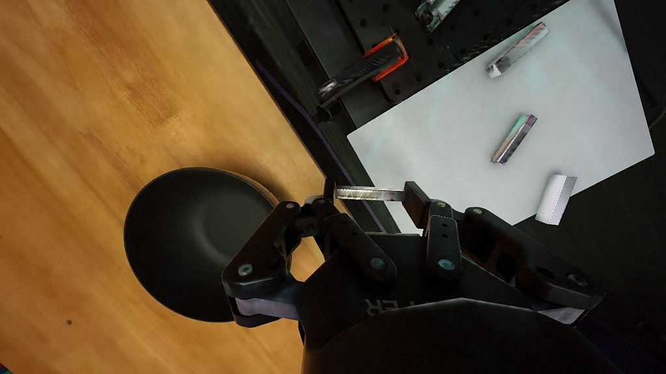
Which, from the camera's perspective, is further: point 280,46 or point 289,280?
point 280,46

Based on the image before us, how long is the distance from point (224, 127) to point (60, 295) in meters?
0.356

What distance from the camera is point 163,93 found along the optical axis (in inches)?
9.24

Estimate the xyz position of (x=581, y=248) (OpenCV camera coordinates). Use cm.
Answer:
(130.9, 32.4, 105.0)

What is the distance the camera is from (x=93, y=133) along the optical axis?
0.245 m

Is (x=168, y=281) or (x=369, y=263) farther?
(x=168, y=281)

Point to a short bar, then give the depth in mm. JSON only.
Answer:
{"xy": [400, 197], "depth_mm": 162}

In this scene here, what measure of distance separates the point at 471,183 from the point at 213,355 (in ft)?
1.465

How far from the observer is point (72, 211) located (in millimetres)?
265

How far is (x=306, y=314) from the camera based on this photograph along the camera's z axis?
0.064 metres

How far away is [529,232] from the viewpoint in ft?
3.401

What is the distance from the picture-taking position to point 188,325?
0.980ft

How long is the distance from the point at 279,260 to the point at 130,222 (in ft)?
0.720

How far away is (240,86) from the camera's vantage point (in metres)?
0.232

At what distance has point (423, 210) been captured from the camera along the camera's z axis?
0.433ft

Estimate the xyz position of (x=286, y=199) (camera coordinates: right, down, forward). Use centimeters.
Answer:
(-6.0, 1.6, 25.8)

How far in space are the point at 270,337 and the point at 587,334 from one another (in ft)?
4.512

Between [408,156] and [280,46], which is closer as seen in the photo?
[408,156]
